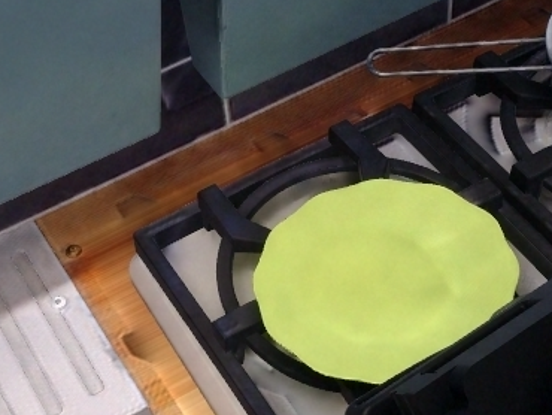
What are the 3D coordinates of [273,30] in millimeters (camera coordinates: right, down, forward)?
(-1, -71, 439)

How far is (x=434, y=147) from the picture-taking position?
46.6 cm

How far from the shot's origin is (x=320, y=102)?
52.1cm

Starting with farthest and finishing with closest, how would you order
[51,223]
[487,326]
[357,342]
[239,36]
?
[51,223], [239,36], [357,342], [487,326]

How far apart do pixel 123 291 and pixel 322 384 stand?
0.108 metres

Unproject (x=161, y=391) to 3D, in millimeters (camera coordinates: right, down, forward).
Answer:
(-44, 72, 418)

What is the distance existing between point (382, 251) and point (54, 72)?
0.139 meters

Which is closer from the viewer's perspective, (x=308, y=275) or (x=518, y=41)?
(x=308, y=275)

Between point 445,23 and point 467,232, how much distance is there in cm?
17.0

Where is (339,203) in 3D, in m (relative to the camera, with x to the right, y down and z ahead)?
(0.025, -0.001, 0.427)

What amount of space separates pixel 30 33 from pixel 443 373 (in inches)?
7.93

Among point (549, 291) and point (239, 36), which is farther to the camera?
point (239, 36)

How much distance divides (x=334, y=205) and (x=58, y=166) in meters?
0.110

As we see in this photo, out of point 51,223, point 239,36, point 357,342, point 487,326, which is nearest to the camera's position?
point 487,326

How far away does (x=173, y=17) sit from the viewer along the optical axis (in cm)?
45.4

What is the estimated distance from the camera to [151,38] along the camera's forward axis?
0.401 metres

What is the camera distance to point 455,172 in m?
0.457

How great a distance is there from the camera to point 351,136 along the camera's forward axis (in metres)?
0.460

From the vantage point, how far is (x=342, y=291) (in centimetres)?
40.3

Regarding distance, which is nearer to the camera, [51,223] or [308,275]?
[308,275]

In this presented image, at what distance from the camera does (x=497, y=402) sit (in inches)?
9.01

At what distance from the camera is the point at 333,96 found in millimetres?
523

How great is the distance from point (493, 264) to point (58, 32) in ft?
0.578
